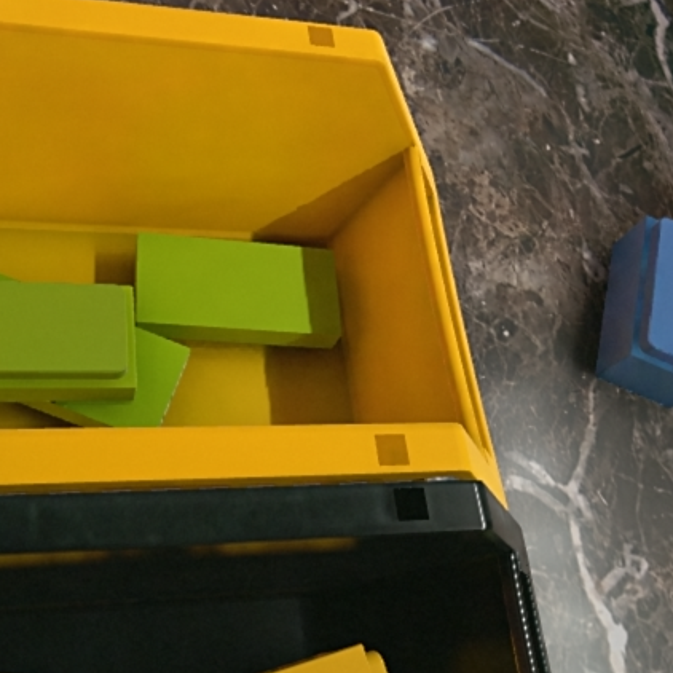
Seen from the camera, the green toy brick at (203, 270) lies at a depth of 22 centimetres.
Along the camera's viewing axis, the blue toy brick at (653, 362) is 26 centimetres out.
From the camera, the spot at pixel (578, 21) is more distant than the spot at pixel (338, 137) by 15 centimetres.
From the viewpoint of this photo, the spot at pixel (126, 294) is 20 centimetres away.
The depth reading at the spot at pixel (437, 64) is 33 centimetres.
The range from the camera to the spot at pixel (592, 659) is 23 centimetres.
